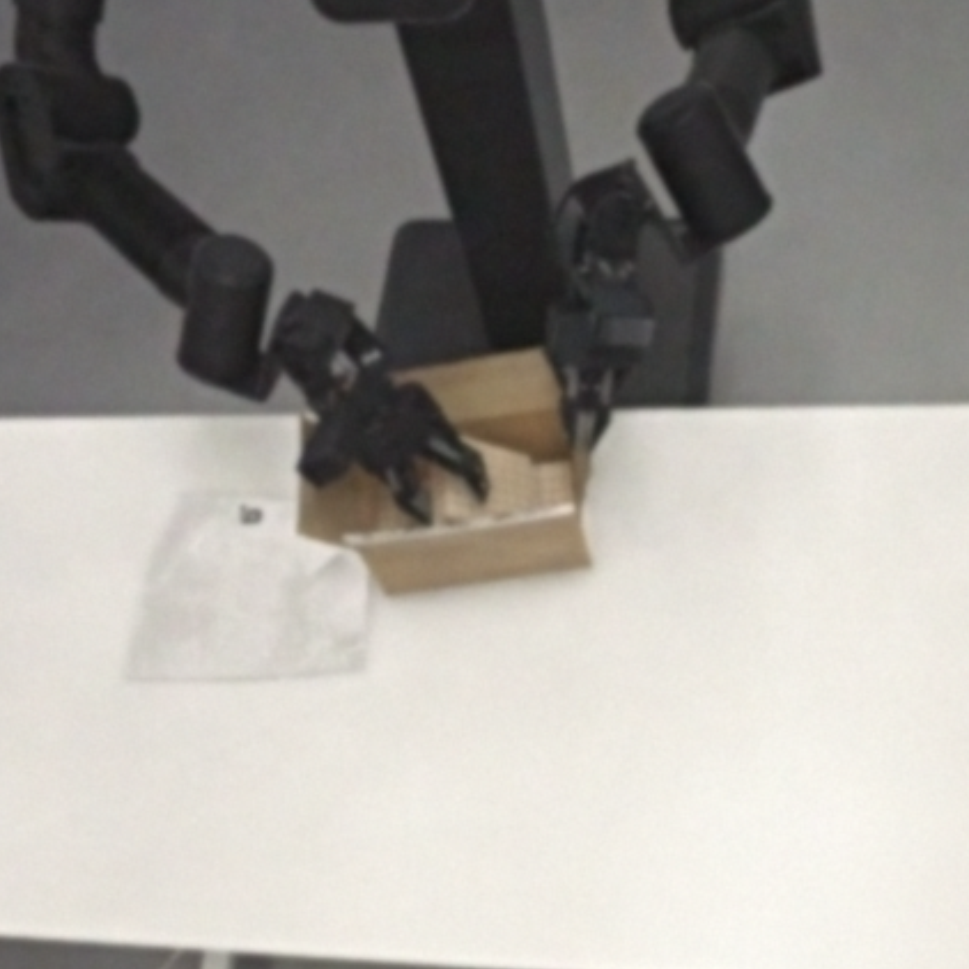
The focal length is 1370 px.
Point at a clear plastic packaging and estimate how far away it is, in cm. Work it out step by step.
Pixel: (210, 588)
Opposite edges: (142, 586), (367, 586)
Span in the image = 367 - 142 = 225 px
True span ≈ 25.3 cm
Depth = focal length * true span / span in the image = 1370 * 25.3 / 225 = 154.0 cm
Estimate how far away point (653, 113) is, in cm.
117.6
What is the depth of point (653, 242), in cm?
227.6
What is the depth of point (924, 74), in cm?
265.0
